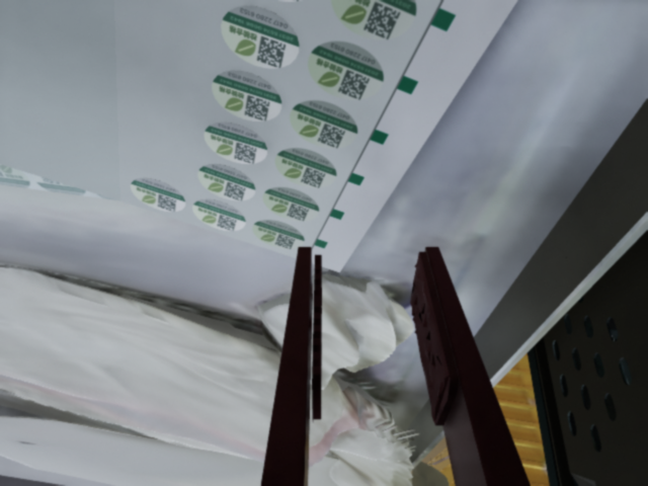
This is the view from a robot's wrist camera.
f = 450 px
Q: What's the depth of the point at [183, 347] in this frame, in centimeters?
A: roughly 28.3 cm
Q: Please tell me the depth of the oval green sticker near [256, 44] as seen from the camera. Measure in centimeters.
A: roughly 13.4 cm
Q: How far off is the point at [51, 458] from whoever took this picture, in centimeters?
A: roughly 49.5 cm
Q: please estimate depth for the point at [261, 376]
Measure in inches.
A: roughly 10.9 in
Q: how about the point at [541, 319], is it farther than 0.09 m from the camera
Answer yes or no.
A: yes
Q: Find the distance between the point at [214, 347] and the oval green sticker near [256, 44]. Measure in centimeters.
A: roughly 19.1 cm
